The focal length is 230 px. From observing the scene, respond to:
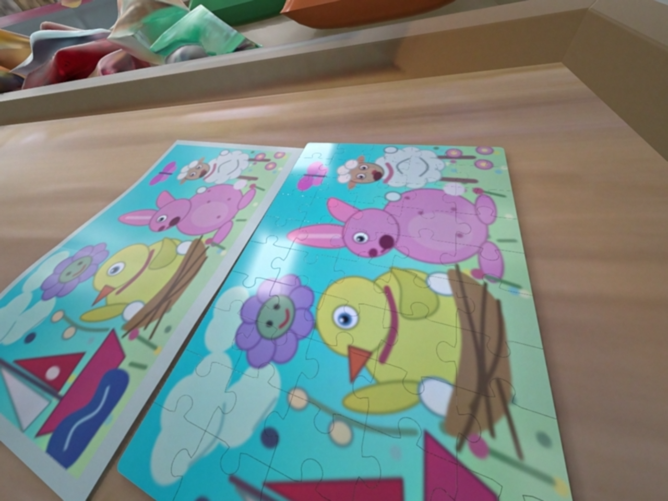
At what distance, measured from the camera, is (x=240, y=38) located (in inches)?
9.82

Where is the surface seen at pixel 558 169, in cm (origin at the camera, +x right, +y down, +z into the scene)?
(9.4, -3.4, 9.6)

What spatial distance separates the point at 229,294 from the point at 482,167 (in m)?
0.118

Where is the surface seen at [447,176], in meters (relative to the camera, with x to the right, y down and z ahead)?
(0.050, -0.032, 0.101)

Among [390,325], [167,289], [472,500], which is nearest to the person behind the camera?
[472,500]

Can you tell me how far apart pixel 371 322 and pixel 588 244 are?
7.6 centimetres

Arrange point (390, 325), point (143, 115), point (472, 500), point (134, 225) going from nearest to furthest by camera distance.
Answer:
point (472, 500) → point (390, 325) → point (134, 225) → point (143, 115)

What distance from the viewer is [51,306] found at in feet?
0.313

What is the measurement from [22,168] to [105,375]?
258 millimetres

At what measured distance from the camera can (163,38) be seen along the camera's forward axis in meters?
0.281

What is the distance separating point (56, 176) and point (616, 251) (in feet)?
1.073

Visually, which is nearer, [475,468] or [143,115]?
[475,468]

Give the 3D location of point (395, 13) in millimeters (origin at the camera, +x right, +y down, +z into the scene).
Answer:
(69, -266, 258)

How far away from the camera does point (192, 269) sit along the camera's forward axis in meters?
0.097

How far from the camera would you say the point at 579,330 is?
2.44 inches

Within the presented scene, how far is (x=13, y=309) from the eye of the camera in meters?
0.098

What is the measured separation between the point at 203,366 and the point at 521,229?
4.58 inches

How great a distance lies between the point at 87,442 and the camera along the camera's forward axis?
0.213ft

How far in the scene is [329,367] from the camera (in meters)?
0.065

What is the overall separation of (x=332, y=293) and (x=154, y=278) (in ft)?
0.252

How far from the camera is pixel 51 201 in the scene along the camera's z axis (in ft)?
0.510

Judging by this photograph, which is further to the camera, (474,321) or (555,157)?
(555,157)

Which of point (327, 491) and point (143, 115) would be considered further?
point (143, 115)
